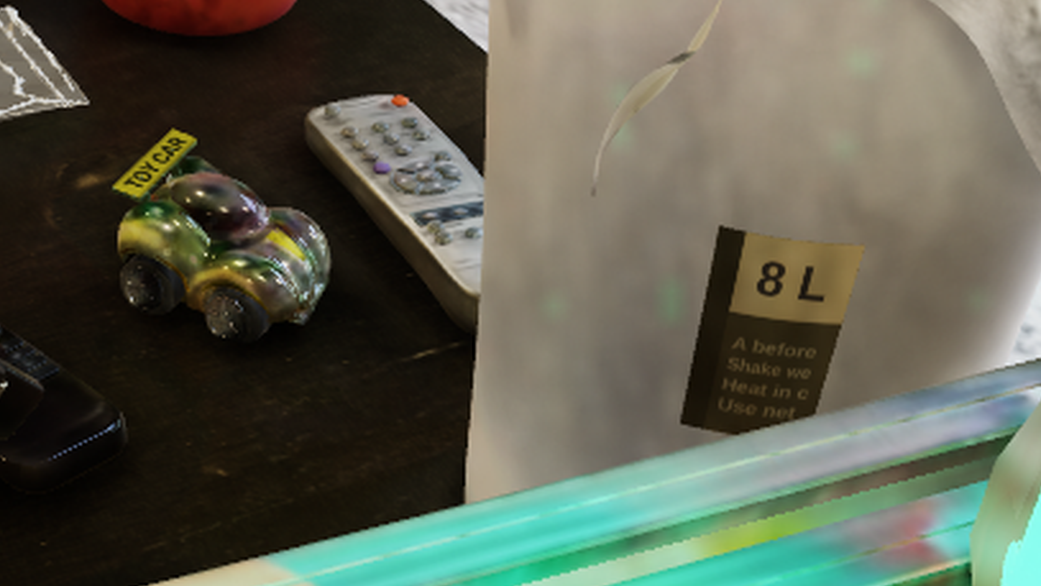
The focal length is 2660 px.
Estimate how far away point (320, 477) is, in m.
0.94
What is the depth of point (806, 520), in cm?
40.6
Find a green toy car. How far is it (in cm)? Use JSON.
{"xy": [282, 275], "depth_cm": 98.6}
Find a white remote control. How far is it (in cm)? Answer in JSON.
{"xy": [405, 162], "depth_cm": 107.0}
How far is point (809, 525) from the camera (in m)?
0.41
